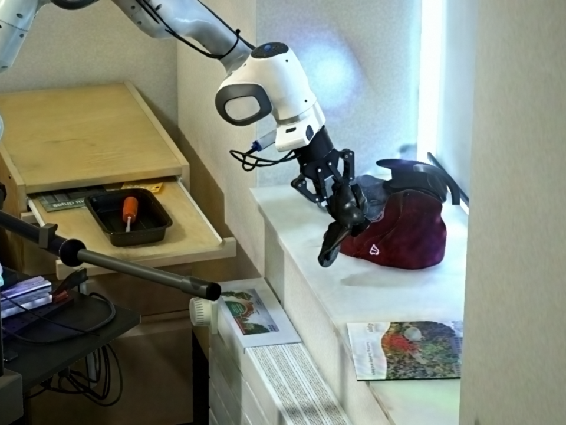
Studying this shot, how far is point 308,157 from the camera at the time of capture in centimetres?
415.0

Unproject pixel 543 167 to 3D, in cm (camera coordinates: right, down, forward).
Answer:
(35.8, -6.1, 301.6)

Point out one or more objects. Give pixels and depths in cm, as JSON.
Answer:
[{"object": "printed paper", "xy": [388, 357], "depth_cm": 401.4}, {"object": "black container", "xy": [159, 220], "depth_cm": 469.8}, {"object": "dark red cap", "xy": [417, 234], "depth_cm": 435.4}, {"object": "black cap", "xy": [419, 181], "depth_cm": 458.6}, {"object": "orange screwdriver", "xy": [128, 204], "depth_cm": 474.3}]

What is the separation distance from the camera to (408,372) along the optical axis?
155.97 inches

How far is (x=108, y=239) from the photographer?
4635mm

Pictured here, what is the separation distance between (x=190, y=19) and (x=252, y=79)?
0.528 ft

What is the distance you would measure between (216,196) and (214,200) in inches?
0.99

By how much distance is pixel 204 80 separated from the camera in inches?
201.20

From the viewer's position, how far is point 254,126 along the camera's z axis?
467.0 cm

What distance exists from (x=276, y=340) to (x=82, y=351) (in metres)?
0.486

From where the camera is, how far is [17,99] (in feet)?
17.326

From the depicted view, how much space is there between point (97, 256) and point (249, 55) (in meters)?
0.830

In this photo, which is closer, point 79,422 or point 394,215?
point 394,215

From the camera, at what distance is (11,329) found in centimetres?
416.2

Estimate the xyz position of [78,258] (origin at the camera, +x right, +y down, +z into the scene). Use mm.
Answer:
(-328, 73, 3518)

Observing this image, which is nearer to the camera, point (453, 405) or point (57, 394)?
point (453, 405)

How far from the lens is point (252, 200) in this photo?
476.5 centimetres
